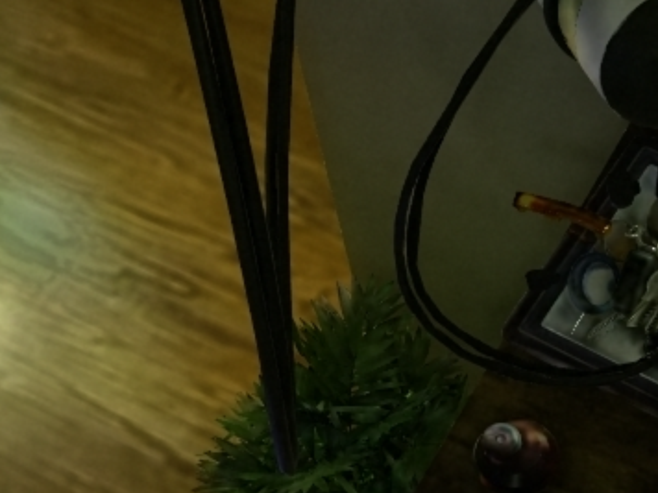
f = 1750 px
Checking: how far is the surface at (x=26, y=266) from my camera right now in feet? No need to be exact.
Estimated at 7 feet.
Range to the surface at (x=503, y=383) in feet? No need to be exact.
The camera is 3 feet from the surface at (x=503, y=383).
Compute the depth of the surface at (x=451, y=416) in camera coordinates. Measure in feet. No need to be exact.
4 feet or so.
